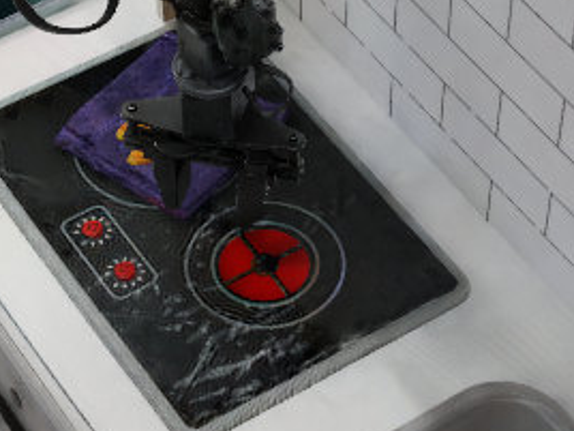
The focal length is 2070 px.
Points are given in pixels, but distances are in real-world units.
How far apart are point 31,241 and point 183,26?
0.207 metres

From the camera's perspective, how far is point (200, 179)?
120.1 cm

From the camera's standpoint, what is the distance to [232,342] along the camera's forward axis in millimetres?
1138

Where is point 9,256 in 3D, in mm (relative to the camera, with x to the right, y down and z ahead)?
(-158, 23, 1182)

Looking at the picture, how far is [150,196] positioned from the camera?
1.198 m

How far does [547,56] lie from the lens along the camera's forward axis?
105.6 centimetres

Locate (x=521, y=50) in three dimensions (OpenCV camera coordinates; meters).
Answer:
(0.122, -0.086, 1.076)

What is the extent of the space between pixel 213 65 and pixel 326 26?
248 mm

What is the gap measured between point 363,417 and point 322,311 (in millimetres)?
71

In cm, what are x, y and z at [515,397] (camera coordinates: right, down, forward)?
(12.2, 9.8, 111.2)

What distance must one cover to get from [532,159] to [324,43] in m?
0.216

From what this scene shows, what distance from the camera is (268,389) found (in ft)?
3.667

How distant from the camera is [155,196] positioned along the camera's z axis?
119.8 cm

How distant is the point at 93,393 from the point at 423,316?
187mm

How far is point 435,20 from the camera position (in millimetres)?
1144

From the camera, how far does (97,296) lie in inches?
45.59

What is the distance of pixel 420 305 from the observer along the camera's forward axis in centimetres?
115.4

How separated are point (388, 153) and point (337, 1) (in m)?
0.098
